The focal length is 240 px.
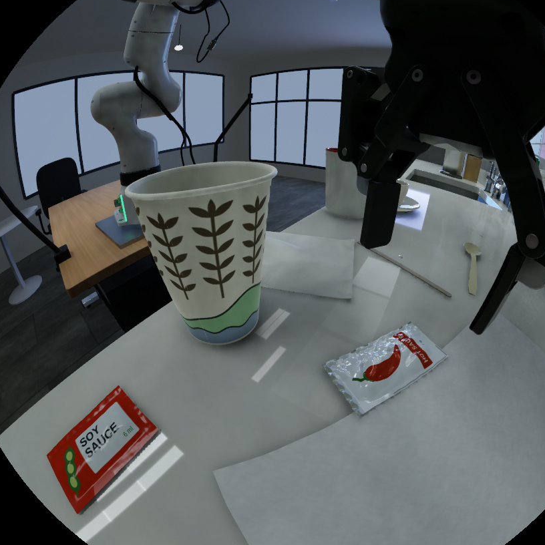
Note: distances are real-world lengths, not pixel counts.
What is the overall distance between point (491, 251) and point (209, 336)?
1.440 ft

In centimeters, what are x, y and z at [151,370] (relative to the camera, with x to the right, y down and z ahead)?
(-8.6, 6.8, 14.4)

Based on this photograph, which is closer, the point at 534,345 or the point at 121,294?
the point at 534,345

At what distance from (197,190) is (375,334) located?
0.16 metres

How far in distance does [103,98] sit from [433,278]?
0.72 m

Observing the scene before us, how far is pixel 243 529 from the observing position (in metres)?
0.06

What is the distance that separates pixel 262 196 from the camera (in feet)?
0.39

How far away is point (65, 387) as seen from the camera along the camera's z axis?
0.390ft

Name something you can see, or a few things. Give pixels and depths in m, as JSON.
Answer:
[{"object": "white tissue", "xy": [293, 268], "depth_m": 0.247}, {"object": "white packet", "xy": [405, 350], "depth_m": 0.145}, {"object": "flat red rectangle", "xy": [121, 424], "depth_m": 0.103}, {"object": "patterned paper coffee cup", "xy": [215, 261], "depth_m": 0.119}]

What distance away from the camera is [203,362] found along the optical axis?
6.01 inches

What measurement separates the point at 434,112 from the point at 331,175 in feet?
0.97

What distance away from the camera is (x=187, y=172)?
15.9 cm

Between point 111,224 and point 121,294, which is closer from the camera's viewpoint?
point 111,224

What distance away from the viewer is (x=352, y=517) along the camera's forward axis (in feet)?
0.21

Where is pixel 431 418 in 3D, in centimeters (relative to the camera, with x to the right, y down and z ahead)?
(9.3, 9.0, 10.2)

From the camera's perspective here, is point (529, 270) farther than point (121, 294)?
No

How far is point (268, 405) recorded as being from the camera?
0.415 feet

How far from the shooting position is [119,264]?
0.47 m
